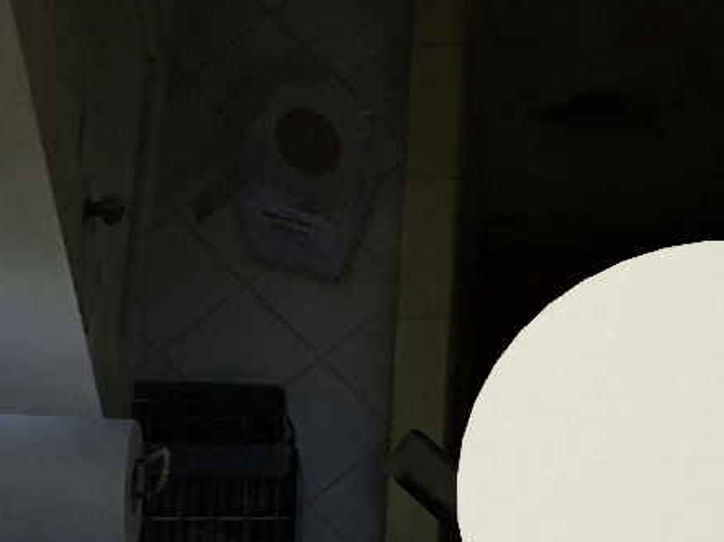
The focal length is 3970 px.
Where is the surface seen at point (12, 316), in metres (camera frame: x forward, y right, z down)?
(3.105, -0.274, 0.036)

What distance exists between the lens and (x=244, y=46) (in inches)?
158.56

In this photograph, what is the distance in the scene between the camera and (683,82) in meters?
4.531

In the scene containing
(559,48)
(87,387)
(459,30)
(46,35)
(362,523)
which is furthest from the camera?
(559,48)

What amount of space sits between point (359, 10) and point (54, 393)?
930mm

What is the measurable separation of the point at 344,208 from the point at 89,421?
28.96 inches

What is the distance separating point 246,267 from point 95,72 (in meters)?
0.716

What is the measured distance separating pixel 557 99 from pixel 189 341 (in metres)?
0.855

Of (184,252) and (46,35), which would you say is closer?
(46,35)

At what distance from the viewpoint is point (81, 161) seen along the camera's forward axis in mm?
3149

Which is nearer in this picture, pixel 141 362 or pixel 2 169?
pixel 2 169

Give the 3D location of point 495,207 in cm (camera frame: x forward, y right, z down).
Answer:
(481.6, 16.2, -7.7)

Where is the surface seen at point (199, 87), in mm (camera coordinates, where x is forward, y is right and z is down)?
(4008, -164, -185)

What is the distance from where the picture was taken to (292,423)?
382.2 cm

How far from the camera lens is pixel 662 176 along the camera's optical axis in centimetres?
472.2

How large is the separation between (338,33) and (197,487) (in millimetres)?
537

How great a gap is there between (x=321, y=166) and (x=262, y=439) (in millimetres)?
272

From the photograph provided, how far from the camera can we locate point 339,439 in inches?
150.03

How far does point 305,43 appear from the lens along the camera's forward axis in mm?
4025

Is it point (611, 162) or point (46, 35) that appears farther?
point (611, 162)

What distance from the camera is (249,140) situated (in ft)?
12.439

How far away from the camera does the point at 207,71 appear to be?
401.6cm

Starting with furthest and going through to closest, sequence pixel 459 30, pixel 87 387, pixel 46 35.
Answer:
1. pixel 459 30
2. pixel 87 387
3. pixel 46 35
